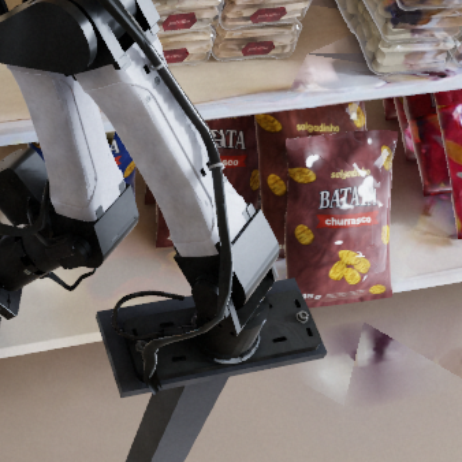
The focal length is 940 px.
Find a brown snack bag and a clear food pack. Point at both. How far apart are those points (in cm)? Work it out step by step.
Brown snack bag: at (341, 185), depth ≈ 136.3 cm
Clear food pack: at (420, 21), depth ≈ 112.6 cm
Offset across the image ≈ 16.8 cm
Depth offset = 136.3 - 112.6 = 23.7 cm
Straight-line distance = √(offset across the image² + depth offset²) = √(16.8² + 23.7²) = 29.1 cm
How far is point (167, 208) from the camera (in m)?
0.829
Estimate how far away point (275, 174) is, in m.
1.379
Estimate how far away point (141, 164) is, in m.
0.809
